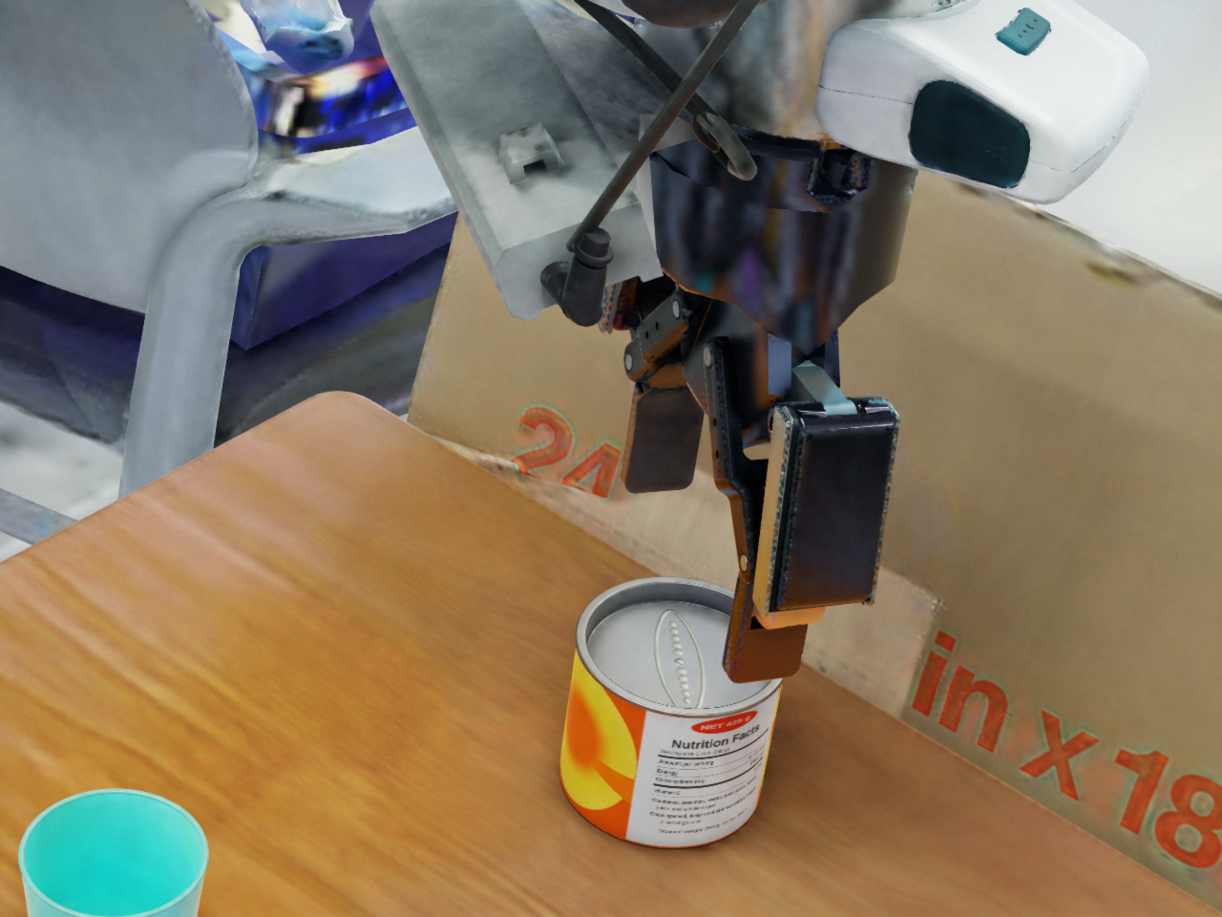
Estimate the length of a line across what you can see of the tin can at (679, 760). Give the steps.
Physical size ≈ 6.3 cm
Edge pixels: (563, 739), (763, 775)
Size in the image = √((763 − 563)² + (775 − 739)²) = 203 px
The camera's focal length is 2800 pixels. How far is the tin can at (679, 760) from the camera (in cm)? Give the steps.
Distance from the camera = focal length × physical size / size in the image = 2800 × 6.3 / 203 = 86.9 cm
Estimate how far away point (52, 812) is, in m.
0.749
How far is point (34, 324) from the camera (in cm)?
146.9
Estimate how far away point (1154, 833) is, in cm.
90.9
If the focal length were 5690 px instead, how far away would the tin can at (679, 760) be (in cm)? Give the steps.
Distance from the camera = focal length × physical size / size in the image = 5690 × 6.3 / 203 = 176.6 cm
